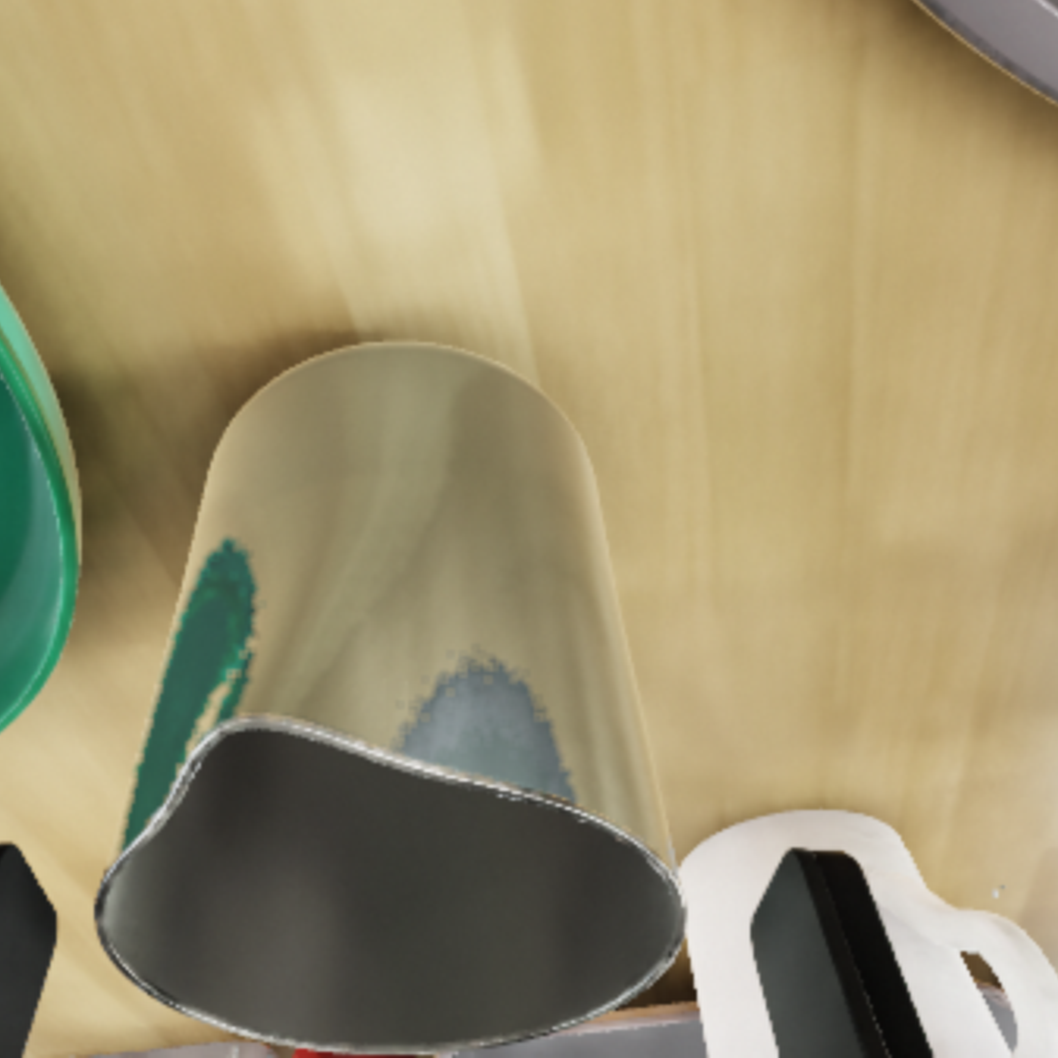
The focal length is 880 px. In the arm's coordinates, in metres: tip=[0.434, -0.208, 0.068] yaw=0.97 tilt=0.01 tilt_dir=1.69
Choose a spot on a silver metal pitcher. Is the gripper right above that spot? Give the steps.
Silver metal pitcher: pixel (494, 852)
Spot straight below the gripper: (408, 476)
Error right in the image ≈ 0.014 m
Error up in the image ≈ -0.031 m
Image right, in the arm's axes = (cos(yaw), sin(yaw)) = (cos(0.97), sin(0.97)) = (0.565, 0.825)
Image up, in the arm's axes = (-sin(yaw), cos(yaw)) = (-0.825, 0.565)
Move = error right × image right + error up × image up = 0.014 × (0.565, 0.825) + (-0.031) × (-0.825, 0.565) = (0.033, -0.006) m
Target = tip + move = (0.434, -0.208) + (0.033, -0.006) = (0.467, -0.214) m
Length of the move = √(0.033² + (-0.006)²) = 0.034 m
Lined up (within 0.02 m)? 0.034 ≥ 0.02, so no
